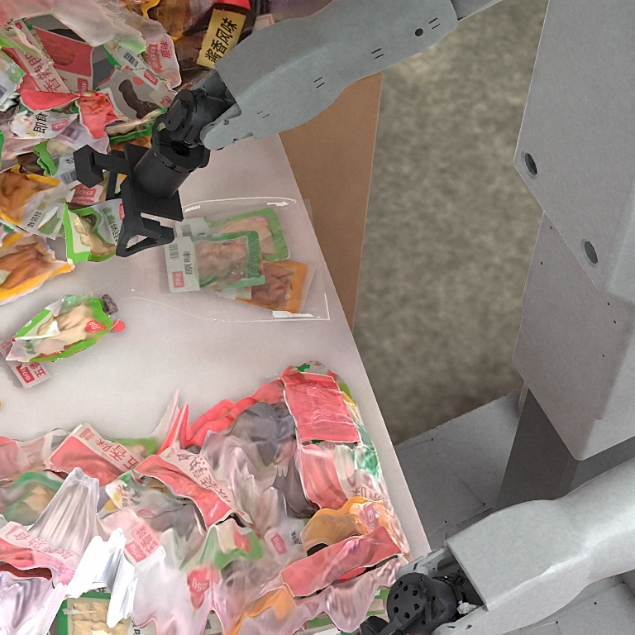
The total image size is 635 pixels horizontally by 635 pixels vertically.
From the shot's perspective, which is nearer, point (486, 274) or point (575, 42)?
point (575, 42)

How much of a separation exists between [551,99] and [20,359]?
81.9 cm

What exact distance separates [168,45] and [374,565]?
822 millimetres

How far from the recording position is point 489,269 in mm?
3575

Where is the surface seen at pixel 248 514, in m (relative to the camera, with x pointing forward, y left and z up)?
(2.437, 0.081, -0.231)

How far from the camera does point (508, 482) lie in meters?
2.857

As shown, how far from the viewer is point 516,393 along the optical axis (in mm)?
3179

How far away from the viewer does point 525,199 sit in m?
3.651

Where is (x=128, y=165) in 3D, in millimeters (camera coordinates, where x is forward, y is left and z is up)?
(2485, 226, 181)

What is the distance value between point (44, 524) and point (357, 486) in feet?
1.254

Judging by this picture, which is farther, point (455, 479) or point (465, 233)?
point (465, 233)

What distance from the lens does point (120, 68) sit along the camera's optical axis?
274.3 centimetres

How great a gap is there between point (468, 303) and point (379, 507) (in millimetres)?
1128

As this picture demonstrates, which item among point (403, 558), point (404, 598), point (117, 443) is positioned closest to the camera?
point (404, 598)

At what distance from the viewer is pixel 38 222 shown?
8.743 ft

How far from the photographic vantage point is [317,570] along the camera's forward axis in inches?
92.83

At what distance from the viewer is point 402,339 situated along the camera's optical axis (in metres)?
3.498
